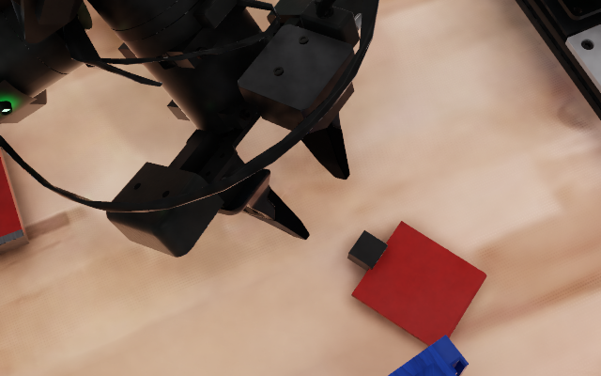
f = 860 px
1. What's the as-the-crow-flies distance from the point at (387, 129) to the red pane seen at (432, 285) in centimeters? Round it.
11
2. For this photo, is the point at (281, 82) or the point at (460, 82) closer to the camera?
point at (281, 82)
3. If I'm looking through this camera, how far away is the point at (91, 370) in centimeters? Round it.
50
